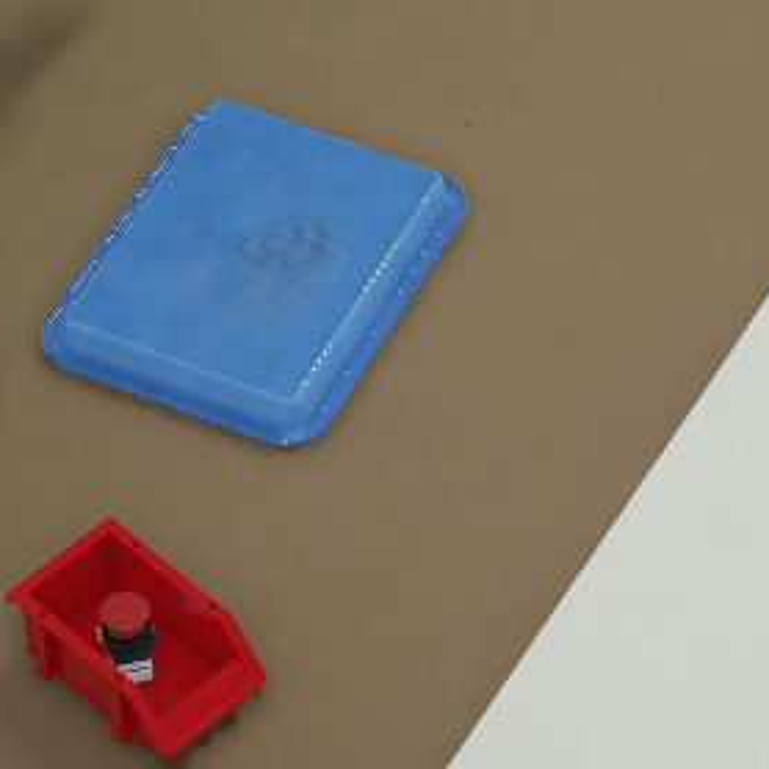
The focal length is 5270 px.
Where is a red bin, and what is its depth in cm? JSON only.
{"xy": [65, 640], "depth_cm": 410.2}
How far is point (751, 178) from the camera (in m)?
4.52
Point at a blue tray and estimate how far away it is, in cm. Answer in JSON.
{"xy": [280, 325], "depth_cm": 437.2}
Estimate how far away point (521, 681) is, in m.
4.16
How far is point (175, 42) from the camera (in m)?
4.65
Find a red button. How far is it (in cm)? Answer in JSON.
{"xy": [114, 623], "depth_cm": 411.6}
